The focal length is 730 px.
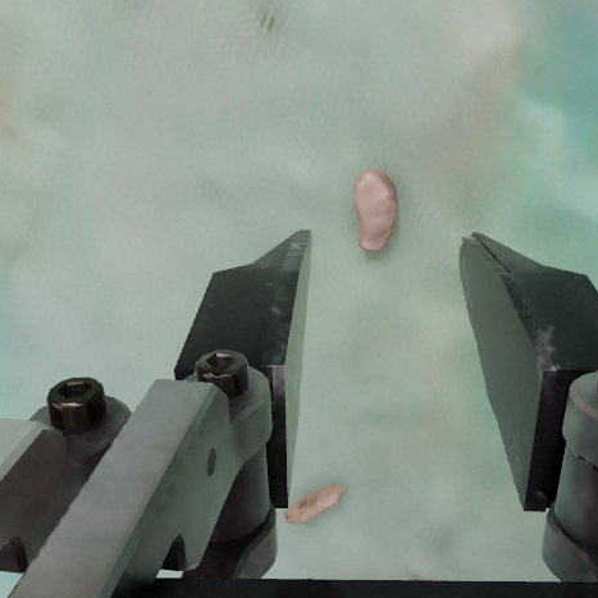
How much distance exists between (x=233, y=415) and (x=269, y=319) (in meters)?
0.023

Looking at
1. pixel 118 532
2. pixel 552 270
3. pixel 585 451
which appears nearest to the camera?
pixel 118 532

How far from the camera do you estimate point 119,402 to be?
0.244 ft

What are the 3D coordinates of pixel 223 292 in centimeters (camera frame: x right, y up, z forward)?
(-1.0, 0.1, 9.9)

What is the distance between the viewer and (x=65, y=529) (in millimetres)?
48

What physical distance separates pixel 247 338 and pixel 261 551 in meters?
0.024

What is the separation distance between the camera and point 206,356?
2.92 inches

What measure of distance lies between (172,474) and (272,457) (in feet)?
0.116

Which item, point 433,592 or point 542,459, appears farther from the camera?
point 542,459

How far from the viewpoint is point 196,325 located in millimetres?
91

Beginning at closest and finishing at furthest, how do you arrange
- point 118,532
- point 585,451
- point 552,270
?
1. point 118,532
2. point 585,451
3. point 552,270

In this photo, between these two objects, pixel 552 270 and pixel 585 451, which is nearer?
pixel 585 451

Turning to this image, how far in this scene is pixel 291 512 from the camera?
0.647 feet

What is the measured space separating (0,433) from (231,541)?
0.099 feet

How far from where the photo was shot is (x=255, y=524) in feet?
0.259

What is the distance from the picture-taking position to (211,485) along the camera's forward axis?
6.3 cm

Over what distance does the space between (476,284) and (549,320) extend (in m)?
0.031

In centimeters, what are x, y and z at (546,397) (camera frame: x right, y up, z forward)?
(2.8, -1.1, 8.2)

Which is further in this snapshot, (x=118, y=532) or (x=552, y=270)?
(x=552, y=270)

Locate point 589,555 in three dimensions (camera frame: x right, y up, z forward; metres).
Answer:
(0.031, -0.027, 0.075)

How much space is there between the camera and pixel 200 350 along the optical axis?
0.281 ft

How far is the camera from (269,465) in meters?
0.088
